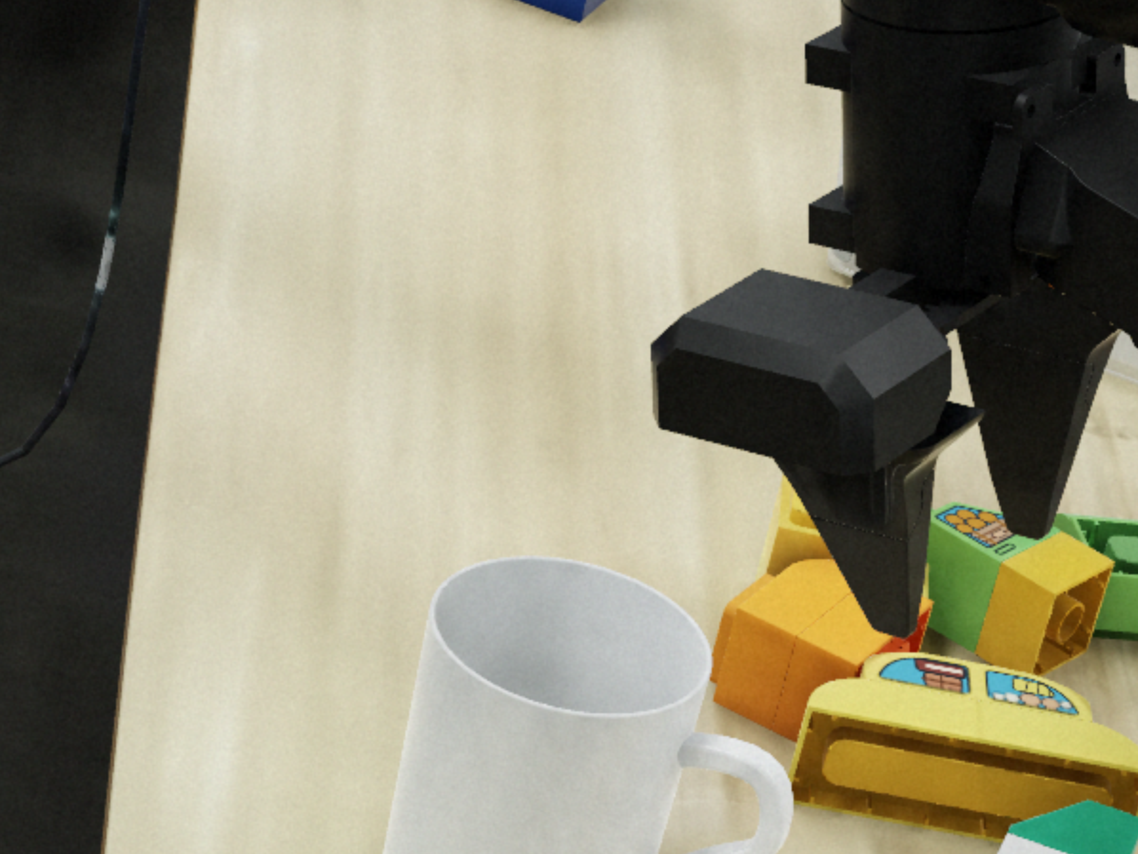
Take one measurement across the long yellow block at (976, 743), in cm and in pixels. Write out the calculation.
Real size ≈ 4.9 cm
Edges: (959, 834), (991, 665)
Size in pixels = √((991 − 959)² + (834 − 665)²) = 172 px
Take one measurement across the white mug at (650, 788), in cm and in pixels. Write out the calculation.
Real size ≈ 9.8 cm
Edges: (403, 742), (792, 815)
Size in pixels = √((792 − 403)² + (815 − 742)²) = 396 px
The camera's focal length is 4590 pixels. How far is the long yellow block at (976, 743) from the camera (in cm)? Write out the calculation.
Distance = focal length × real size / size in pixels = 4590 × 4.9 / 172 = 130.8 cm
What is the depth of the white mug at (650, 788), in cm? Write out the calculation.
Distance = focal length × real size / size in pixels = 4590 × 9.8 / 396 = 113.6 cm
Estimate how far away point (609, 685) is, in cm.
117.3
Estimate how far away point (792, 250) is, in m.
1.525
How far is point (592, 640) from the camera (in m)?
1.170
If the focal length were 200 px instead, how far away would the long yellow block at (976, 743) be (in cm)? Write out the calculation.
Distance = focal length × real size / size in pixels = 200 × 4.9 / 172 = 5.7 cm
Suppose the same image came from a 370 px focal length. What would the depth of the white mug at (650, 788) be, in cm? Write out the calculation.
Distance = focal length × real size / size in pixels = 370 × 9.8 / 396 = 9.2 cm
